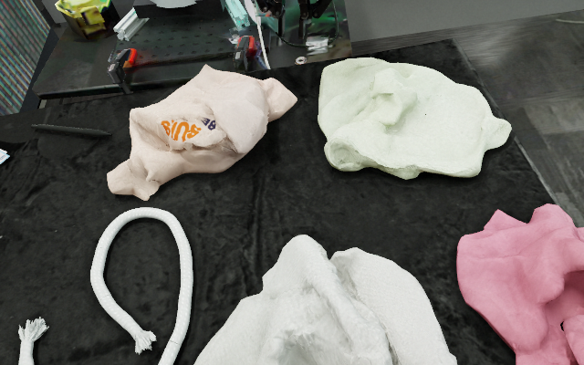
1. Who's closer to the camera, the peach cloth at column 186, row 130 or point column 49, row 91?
Should be the peach cloth at column 186, row 130.
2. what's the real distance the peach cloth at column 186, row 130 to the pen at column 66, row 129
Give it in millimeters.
Around 240 mm, point to point.
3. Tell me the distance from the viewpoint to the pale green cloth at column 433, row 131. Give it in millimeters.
533 mm from the camera.
